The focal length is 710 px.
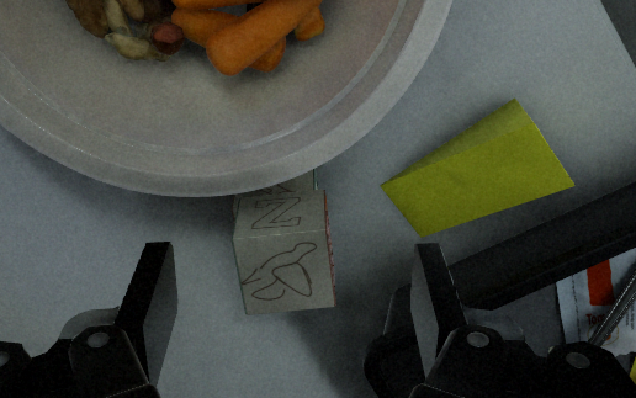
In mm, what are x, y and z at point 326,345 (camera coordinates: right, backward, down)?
(4, -318, 65)

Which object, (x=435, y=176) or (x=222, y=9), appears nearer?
(x=222, y=9)

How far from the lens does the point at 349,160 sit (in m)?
0.28

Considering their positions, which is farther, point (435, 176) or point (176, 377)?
point (176, 377)

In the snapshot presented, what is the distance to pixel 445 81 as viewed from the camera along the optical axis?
0.26 meters

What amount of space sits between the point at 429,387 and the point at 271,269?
0.11 m

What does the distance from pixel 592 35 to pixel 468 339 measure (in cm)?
15.6

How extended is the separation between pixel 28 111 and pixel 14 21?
0.03m

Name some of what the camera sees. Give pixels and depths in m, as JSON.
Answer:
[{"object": "baby carrot", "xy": [221, 49], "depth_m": 0.225}, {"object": "printed block", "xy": [292, 258], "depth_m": 0.227}, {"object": "metal utensil", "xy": [626, 296], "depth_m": 0.293}, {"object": "yellow block", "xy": [487, 181], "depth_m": 0.264}]

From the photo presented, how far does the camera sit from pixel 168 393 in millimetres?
329

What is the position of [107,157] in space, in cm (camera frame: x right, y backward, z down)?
(-6.5, -21.6, -1.3)

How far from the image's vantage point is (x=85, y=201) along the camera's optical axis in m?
0.28

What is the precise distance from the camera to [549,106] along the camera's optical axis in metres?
0.27

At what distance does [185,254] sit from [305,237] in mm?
89

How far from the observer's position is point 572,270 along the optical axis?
0.788 feet

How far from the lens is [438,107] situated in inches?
10.54

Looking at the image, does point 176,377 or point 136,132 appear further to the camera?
point 176,377

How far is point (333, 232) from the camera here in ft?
0.96
